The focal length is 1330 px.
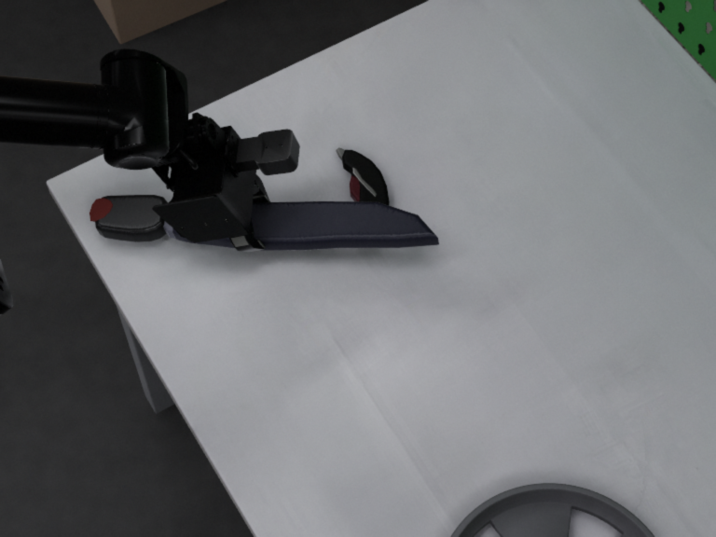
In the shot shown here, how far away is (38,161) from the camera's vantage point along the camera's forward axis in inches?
109.27

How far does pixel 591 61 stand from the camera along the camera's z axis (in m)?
2.00

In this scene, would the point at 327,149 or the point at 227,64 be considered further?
the point at 227,64

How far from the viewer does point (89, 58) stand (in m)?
2.91

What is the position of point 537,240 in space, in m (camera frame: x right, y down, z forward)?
(0.249, -0.039, 1.841)

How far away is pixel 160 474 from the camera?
2.43m

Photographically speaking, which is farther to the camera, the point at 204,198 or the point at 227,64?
the point at 227,64

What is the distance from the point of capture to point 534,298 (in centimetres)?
179.5

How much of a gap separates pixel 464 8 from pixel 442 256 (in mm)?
448

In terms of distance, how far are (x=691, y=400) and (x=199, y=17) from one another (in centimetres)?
165.2

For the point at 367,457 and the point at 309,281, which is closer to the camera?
the point at 367,457

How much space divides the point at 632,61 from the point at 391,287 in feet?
1.77

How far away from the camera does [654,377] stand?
1.74 metres

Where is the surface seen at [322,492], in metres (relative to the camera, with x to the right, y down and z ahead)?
(-0.045, 0.280, 1.655)

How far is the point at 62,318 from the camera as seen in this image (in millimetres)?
2590

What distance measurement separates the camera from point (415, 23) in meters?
2.04

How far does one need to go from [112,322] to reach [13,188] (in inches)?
15.29
